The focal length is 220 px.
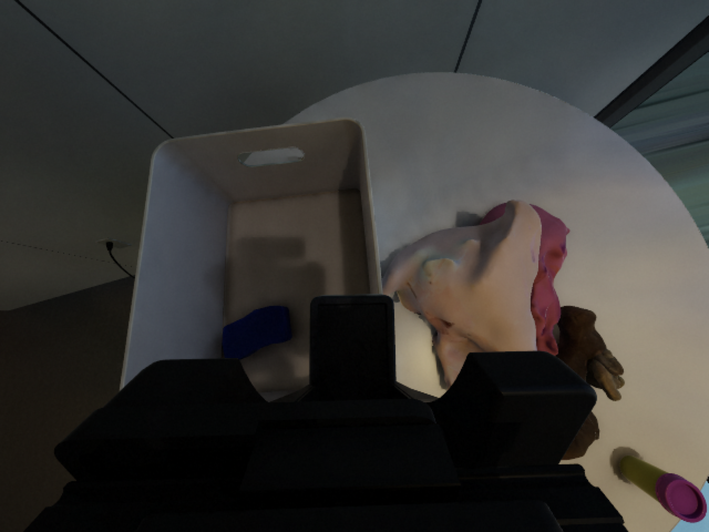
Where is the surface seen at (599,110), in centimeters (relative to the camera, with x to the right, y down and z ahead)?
(136.4, -86.5, 122.1)

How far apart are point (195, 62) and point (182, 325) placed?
67.8cm

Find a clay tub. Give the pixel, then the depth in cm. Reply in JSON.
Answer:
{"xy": [639, 471], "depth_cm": 29.6}

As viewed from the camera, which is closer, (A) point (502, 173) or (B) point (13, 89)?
(A) point (502, 173)

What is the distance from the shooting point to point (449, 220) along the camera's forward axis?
1.362 feet

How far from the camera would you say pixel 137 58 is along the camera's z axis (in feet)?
1.74

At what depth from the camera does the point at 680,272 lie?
36.8 cm

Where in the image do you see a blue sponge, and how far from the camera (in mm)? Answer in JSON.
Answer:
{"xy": [271, 317], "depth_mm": 363}

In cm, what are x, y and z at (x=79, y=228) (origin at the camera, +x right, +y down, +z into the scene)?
(-128.2, -17.3, 102.2)

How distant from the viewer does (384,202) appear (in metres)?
0.43

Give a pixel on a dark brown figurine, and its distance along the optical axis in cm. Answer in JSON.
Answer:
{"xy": [591, 367], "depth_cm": 32.0}

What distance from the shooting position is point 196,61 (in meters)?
0.56

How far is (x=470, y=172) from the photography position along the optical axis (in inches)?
17.02

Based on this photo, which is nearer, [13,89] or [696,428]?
[696,428]

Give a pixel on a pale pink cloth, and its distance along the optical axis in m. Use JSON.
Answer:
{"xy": [491, 307], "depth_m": 0.277}

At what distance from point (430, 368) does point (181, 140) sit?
0.50 meters

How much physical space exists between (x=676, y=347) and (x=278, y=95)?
1.06 meters

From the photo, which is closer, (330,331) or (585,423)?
(330,331)

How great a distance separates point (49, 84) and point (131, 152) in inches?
8.63

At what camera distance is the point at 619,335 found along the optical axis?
0.35 metres

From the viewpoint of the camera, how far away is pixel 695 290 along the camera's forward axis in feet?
1.18
